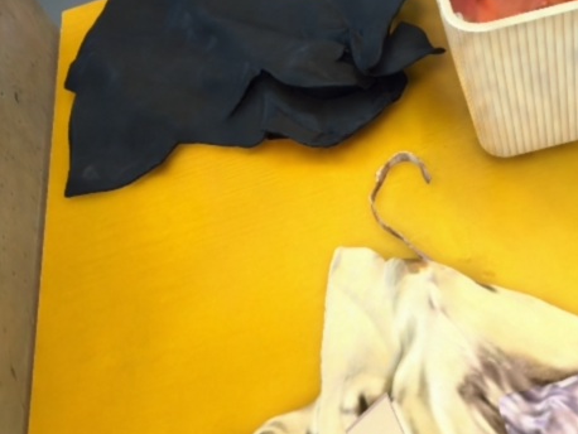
Question: What's nearer the camera in this picture, the spot at pixel [519, 377] or the dark blue clothing at [311, 68]?
Answer: The spot at pixel [519, 377].

Question: How far away from the viewer does the spot at pixel [346, 35] sit?
Answer: 749mm.

Question: Note to self: check how much farther the spot at pixel [32, 370] is from the camera than the spot at pixel [505, 105].
Answer: 95mm.

Question: camera to the spot at pixel [442, 302] longer than camera to the spot at pixel [279, 188]? (Y/N)
Answer: N.

Question: How far back from the lens is the spot at pixel [486, 375]?
Answer: 529mm.

